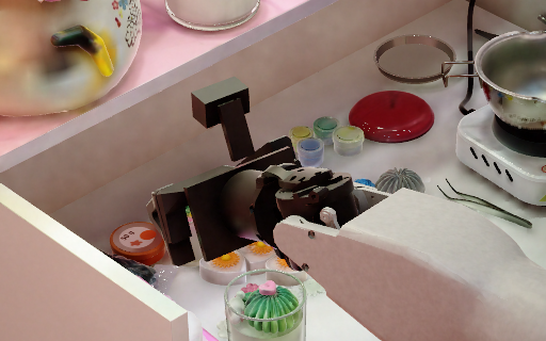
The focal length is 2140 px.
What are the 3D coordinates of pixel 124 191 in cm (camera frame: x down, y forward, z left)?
(2.3, 234.4, 16.3)

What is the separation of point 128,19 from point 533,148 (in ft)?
1.74

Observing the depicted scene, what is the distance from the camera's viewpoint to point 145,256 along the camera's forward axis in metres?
2.22

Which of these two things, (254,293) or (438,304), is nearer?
(438,304)

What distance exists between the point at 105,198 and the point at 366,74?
37.9 cm

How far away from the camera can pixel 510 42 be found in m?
2.33

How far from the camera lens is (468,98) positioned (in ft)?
8.06

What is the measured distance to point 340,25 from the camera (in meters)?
2.52

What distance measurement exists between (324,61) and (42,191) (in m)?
0.42

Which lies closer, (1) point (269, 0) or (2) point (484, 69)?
(1) point (269, 0)

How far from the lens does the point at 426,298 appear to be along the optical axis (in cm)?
157.4

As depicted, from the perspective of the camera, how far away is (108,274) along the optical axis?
5.911 ft

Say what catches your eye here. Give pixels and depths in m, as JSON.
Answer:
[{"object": "red round lid", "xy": [397, 110], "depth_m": 2.434}, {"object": "steel wax pot", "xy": [514, 54], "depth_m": 2.342}, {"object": "shallow round dish", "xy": [400, 66], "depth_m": 2.531}]

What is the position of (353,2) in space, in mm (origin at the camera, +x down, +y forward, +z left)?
(-199, 2525, -95)

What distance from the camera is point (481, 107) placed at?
96.90 inches

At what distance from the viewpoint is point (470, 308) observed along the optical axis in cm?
155.8

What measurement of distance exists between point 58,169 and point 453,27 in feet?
1.89

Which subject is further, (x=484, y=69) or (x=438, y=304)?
(x=484, y=69)
